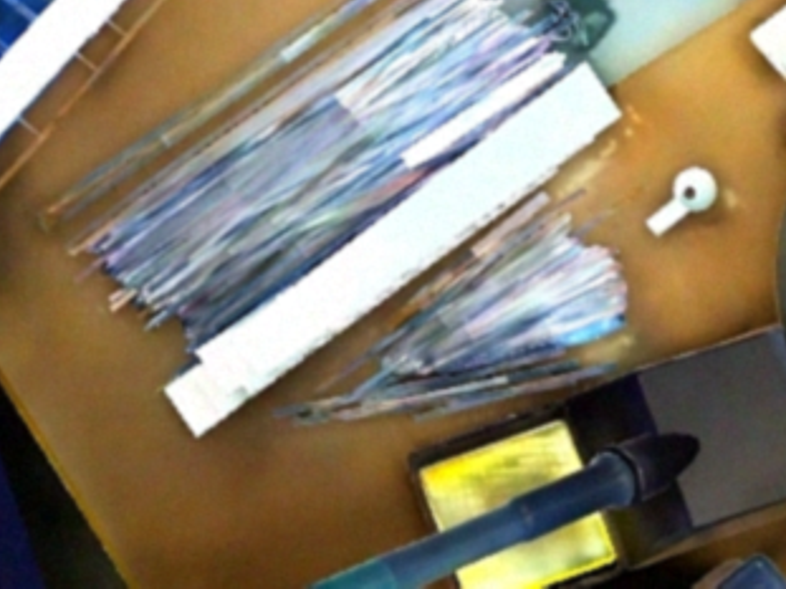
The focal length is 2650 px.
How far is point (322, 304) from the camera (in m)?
1.068
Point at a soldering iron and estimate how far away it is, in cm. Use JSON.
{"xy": [602, 476], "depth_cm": 98.6}
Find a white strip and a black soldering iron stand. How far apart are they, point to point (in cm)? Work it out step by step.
White strip: pixel (451, 213), depth ≈ 107.6 cm
Black soldering iron stand: pixel (756, 436), depth ≈ 102.4 cm
Gap in the image plane ≈ 14.4 cm
Depth gap = 107.6 − 102.4 = 5.2 cm
Distance = √(gap in the image plane² + depth gap²) = √(14.4² + 5.2²) = 15.3 cm
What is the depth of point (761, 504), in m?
1.015
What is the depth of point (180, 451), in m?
1.068
